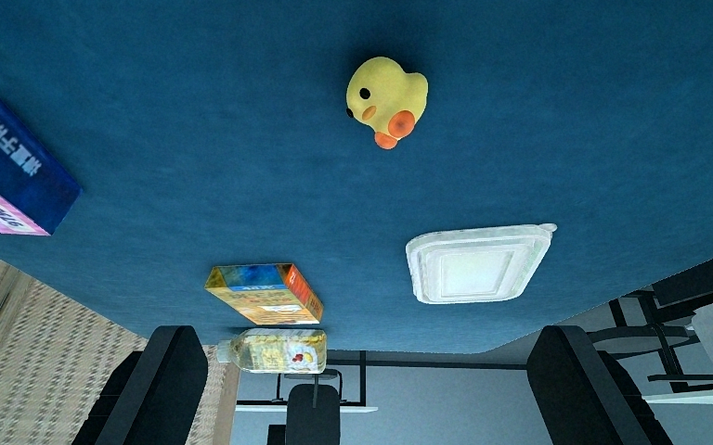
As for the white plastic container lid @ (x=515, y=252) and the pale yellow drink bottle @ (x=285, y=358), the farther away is the pale yellow drink bottle.
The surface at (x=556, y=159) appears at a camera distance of 22.5 centimetres.
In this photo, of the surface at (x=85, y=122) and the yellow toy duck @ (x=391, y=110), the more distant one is the surface at (x=85, y=122).
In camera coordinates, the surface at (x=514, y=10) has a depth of 14.5 centimetres.
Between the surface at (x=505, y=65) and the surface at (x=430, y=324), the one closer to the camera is the surface at (x=505, y=65).
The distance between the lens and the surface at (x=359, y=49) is 16.0 centimetres.
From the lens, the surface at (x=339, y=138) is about 21.0 centimetres away.
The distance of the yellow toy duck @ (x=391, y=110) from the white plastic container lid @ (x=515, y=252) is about 22.0 centimetres.
